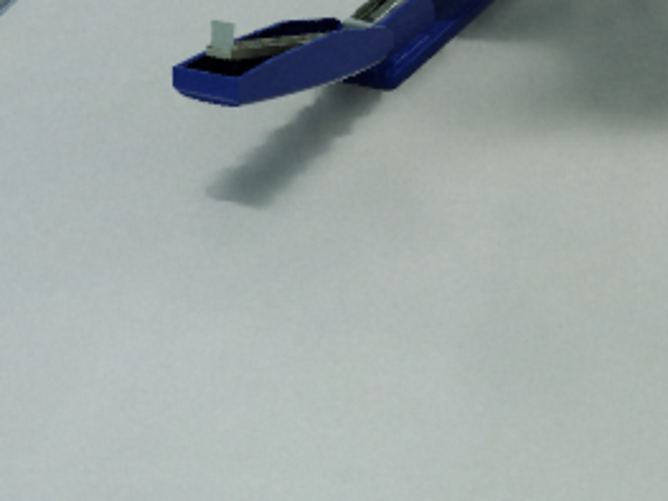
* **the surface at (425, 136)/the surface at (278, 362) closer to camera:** The surface at (278, 362)
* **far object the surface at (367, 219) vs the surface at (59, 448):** The surface at (367, 219)
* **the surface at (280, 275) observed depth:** 461 millimetres
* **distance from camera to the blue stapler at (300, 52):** 504 millimetres
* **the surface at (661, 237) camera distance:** 445 millimetres
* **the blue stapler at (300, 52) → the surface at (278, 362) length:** 142 millimetres
